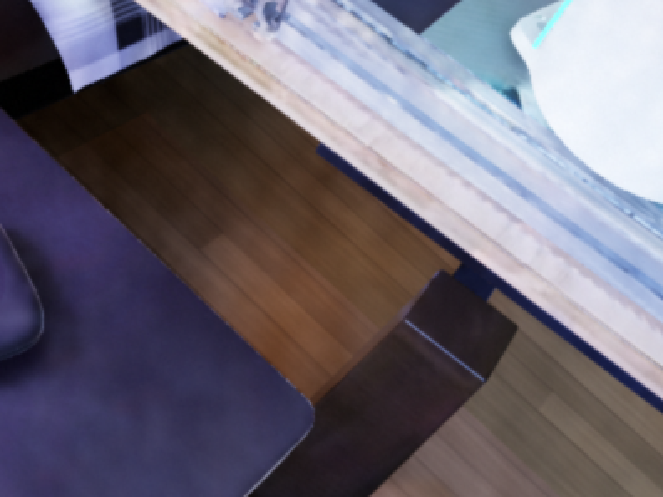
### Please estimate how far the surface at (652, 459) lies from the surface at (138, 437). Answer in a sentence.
I get 1.17m.

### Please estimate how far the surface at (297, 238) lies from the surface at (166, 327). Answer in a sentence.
I get 0.94m.

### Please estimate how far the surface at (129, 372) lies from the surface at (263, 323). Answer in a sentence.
I get 0.84m.

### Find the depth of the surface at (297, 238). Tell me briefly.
Close to 1.41m.

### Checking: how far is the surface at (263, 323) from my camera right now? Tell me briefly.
Maybe 1.29m.

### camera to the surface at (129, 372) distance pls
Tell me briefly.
Around 0.45m.

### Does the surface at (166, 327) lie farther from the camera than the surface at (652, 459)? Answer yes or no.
no

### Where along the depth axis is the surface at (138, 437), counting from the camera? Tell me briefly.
0.43m, roughly.

